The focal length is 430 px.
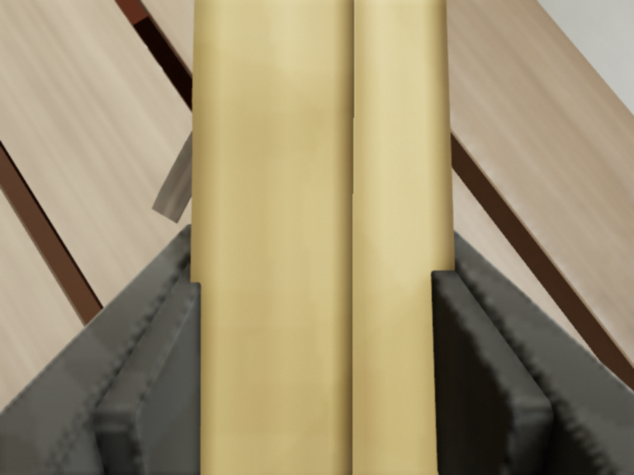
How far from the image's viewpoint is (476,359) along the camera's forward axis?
0.129ft

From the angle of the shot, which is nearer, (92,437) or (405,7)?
(92,437)

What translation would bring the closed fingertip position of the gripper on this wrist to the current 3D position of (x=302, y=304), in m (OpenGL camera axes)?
(-0.002, 0.001, 0.022)

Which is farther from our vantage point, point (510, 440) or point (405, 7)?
point (405, 7)

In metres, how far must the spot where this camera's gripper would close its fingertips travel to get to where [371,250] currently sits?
0.022

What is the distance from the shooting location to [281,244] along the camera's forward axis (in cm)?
5.2

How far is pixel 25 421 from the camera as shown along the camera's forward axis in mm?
30

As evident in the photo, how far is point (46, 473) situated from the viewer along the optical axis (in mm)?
27

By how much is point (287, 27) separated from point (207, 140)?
0.68 inches

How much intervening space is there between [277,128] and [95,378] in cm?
3.3

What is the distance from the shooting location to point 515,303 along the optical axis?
1.77 inches

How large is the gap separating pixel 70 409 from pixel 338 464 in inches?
1.24

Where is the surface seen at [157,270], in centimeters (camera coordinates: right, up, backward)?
(-2.0, -0.4, -5.3)

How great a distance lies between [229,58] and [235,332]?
34 mm

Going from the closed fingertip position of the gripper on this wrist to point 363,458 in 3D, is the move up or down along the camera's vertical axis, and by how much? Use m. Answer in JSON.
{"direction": "down", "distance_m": 0.019}

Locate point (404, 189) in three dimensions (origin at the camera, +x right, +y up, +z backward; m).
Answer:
(0.011, 0.006, -0.055)

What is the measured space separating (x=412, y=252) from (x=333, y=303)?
0.012 m

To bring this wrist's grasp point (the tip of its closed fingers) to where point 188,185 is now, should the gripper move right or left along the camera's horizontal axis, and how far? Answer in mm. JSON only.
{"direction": "left", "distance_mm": 17}

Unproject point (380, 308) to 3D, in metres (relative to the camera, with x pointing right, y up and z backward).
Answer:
(0.008, -0.009, -0.054)

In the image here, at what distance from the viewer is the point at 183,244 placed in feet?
0.200

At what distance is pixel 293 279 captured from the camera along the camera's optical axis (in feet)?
0.170

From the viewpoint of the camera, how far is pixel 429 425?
53 mm

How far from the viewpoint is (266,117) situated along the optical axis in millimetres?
53

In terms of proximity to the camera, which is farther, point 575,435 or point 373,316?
point 373,316

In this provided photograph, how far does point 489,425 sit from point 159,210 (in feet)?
0.160
